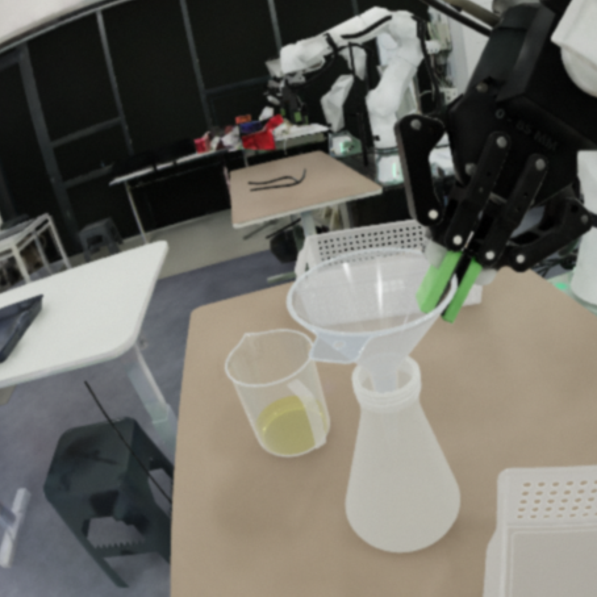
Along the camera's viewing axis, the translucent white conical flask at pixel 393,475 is 28.5 cm out.
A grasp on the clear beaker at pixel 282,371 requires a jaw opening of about 8.2 cm.
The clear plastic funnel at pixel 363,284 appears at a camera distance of 28.8 cm.
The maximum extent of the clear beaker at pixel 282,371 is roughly 13.7 cm.
